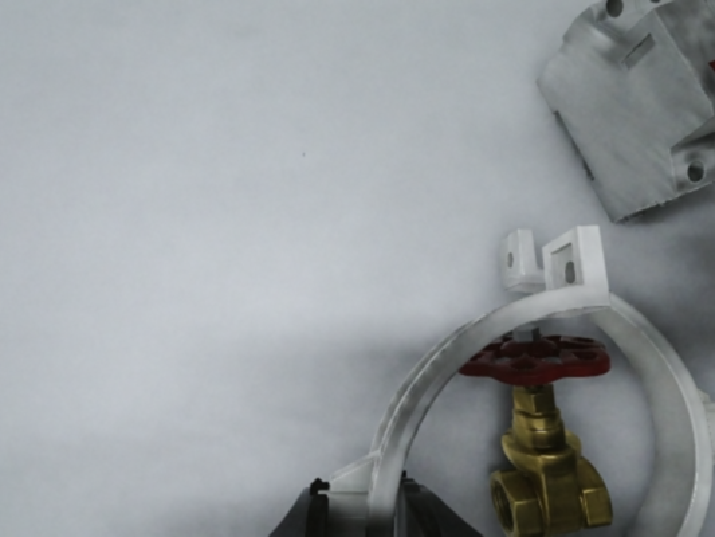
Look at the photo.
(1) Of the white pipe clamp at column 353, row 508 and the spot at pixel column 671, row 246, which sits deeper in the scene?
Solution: In terms of distance to the camera, between the white pipe clamp at column 353, row 508 and the spot at pixel column 671, row 246 the larger belongs to the spot at pixel column 671, row 246.
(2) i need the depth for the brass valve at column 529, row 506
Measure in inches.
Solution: The brass valve at column 529, row 506 is at a depth of 6.0 in.
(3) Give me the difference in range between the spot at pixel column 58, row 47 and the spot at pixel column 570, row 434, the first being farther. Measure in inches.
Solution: Subtracting the depth of the spot at pixel column 570, row 434 from that of the spot at pixel column 58, row 47 gives 1.5 in.
